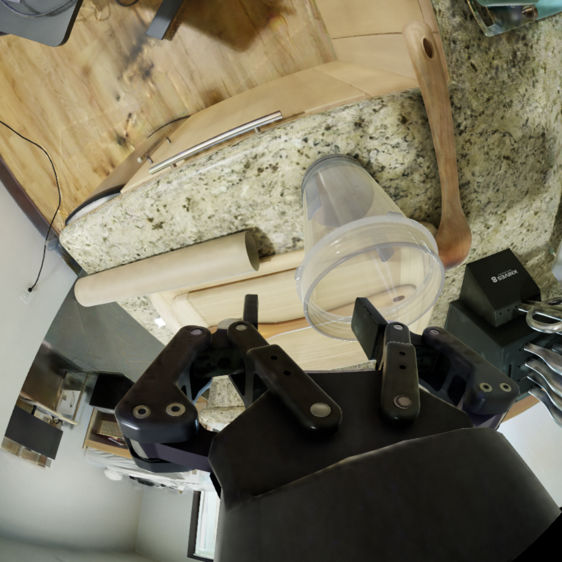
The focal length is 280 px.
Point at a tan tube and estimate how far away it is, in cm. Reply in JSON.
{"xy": [193, 267], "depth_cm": 31.4}
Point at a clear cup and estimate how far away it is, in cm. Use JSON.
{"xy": [403, 278], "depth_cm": 20.2}
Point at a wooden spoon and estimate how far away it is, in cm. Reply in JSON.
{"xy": [420, 51], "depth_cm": 17.1}
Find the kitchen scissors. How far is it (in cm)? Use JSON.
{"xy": [561, 312], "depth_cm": 17.6}
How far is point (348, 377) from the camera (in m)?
0.086
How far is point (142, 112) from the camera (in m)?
1.010
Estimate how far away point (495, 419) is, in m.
0.061
